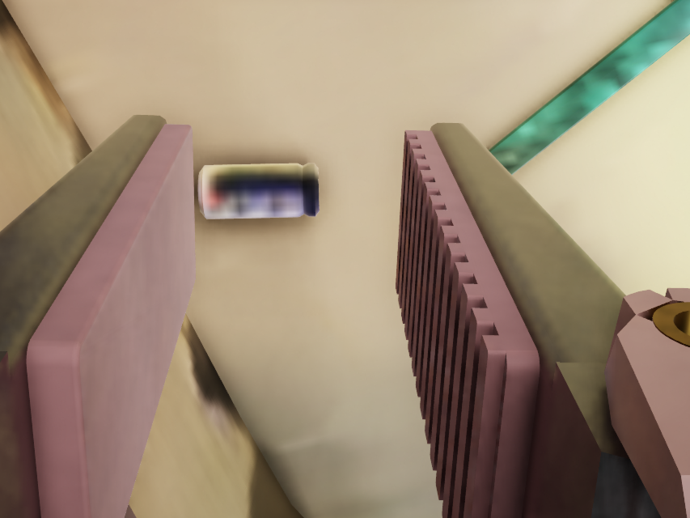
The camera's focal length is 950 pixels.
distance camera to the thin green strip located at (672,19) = 142 millimetres
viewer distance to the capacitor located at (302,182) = 144 millimetres
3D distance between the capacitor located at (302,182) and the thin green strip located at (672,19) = 60 millimetres
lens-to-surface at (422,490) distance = 174 millimetres
